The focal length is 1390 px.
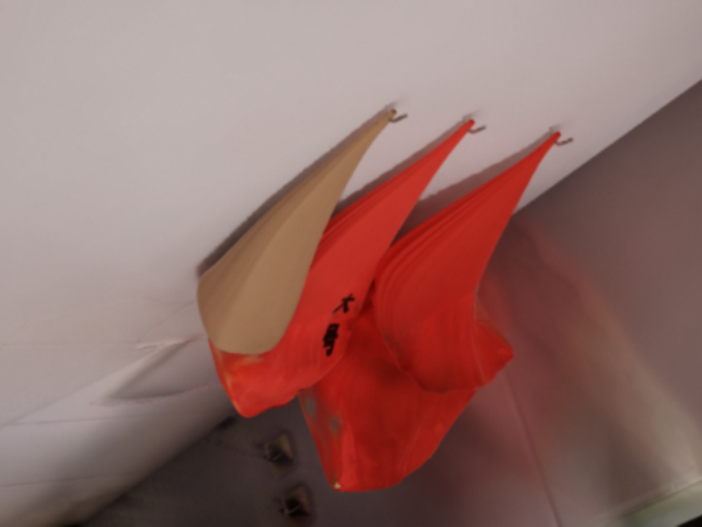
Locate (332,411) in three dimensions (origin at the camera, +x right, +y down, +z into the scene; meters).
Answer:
(-0.025, 0.204, 1.911)

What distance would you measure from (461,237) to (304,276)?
21.5 centimetres

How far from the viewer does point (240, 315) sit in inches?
68.92

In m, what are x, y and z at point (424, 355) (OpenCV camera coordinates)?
(0.097, 0.121, 1.833)

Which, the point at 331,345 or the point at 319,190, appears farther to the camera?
the point at 331,345

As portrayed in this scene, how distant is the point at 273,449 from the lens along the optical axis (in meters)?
2.395

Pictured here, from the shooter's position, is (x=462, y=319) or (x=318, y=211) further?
(x=462, y=319)

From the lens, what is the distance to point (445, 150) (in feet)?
5.518

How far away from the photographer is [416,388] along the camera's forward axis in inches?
75.57

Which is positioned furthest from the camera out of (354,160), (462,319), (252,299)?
(462,319)

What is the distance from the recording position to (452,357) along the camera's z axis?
186.5cm

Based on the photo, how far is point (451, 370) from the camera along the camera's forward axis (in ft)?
6.107

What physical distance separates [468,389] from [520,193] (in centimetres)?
27.9

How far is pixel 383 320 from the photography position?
1.817 metres

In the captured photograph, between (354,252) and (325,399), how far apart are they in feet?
0.819

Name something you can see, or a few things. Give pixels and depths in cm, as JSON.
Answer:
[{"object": "red printed plastic bag", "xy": [333, 323], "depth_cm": 189.1}, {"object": "beige plastic bag", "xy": [246, 315], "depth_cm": 175.2}]

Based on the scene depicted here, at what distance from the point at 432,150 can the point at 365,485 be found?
520mm

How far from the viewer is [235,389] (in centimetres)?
186.8
